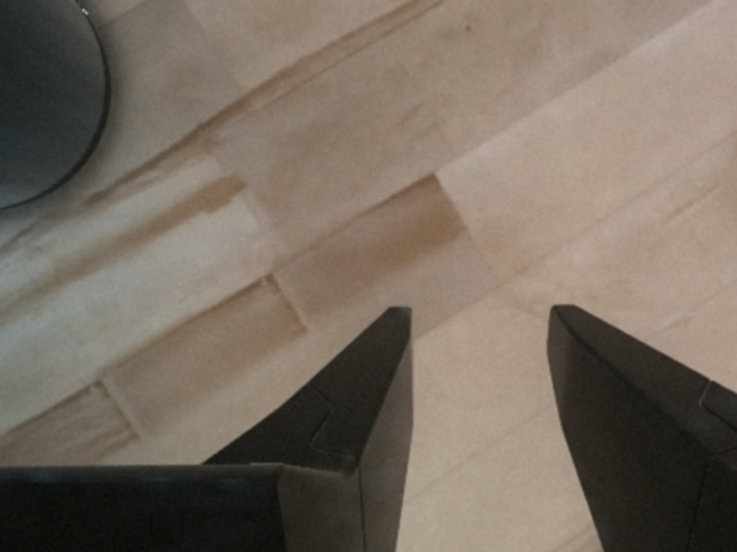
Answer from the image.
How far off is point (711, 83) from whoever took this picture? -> About 8.3 inches from the camera.
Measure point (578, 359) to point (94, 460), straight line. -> approx 6.6 inches
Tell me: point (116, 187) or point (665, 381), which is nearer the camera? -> Closer: point (665, 381)
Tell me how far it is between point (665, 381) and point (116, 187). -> Looks like 6.8 inches.
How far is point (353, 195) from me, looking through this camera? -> Around 8.0 inches.
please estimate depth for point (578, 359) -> Roughly 3.6 inches from the viewpoint.
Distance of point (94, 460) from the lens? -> Close to 7.9 inches.
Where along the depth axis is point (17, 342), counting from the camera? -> Approximately 7.8 inches.
